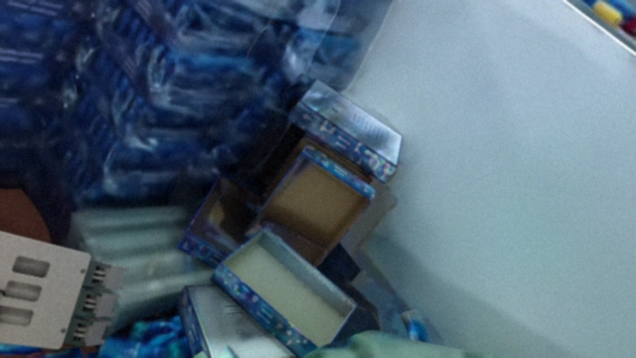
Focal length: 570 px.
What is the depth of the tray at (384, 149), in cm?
80.1
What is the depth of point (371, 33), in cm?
90.0
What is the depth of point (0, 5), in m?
0.680
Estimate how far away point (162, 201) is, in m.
0.871
